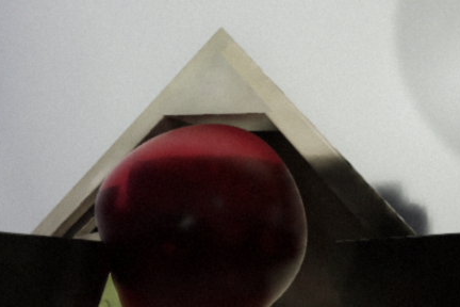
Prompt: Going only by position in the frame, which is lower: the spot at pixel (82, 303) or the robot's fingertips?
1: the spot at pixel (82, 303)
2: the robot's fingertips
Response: 1

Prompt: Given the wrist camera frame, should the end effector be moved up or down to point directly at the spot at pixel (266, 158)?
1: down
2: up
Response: 2

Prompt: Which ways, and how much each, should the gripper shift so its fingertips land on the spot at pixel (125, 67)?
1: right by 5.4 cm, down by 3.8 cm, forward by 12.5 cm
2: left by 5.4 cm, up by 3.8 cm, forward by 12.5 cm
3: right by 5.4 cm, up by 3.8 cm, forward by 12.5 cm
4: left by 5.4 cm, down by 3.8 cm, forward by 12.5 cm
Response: 2

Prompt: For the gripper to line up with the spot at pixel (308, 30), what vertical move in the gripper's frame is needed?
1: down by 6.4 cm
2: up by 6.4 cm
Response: 2

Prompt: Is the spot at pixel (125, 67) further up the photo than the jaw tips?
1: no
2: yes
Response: 2

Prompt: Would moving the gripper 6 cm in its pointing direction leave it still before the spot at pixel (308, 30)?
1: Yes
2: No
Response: 1

